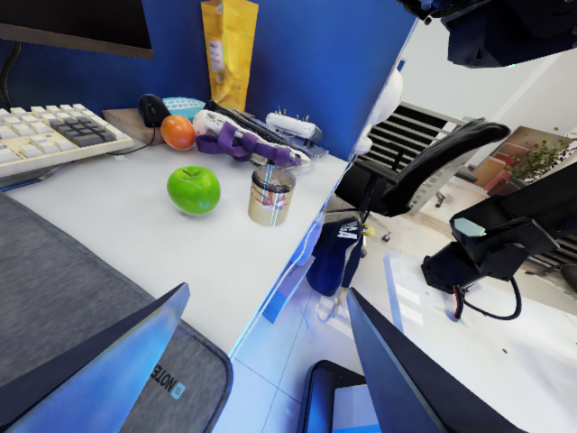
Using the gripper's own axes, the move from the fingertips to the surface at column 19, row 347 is 0.19 m left, 0.07 m down and 0.01 m forward.
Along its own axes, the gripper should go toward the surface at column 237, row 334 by 0.05 m left and 0.12 m down.
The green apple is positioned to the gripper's left.
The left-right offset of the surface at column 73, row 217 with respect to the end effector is 0.30 m left.
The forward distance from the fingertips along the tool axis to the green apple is 0.18 m.
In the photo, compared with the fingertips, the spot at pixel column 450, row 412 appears lower.
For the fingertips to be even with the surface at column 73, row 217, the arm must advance 0.15 m.
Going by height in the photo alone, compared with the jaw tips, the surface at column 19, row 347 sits lower.
